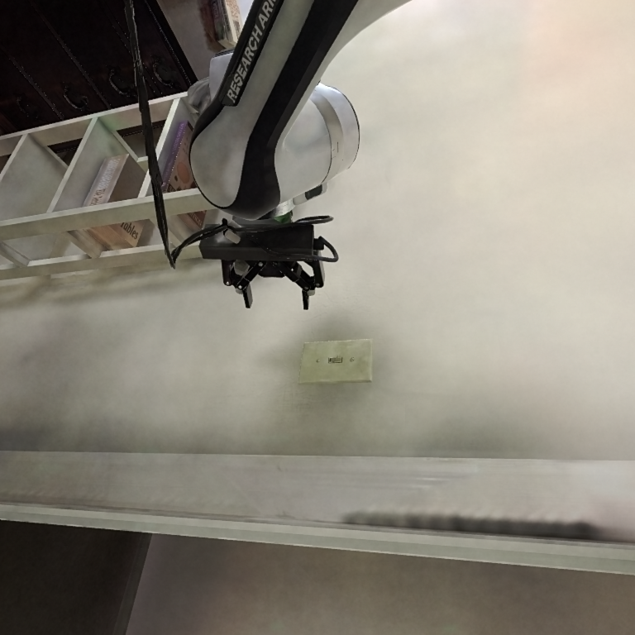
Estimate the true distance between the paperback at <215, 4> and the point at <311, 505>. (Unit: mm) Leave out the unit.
1385
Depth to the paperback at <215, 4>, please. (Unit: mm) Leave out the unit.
1210
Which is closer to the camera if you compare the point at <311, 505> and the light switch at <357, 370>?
point at <311, 505>
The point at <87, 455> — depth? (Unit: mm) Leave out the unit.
712
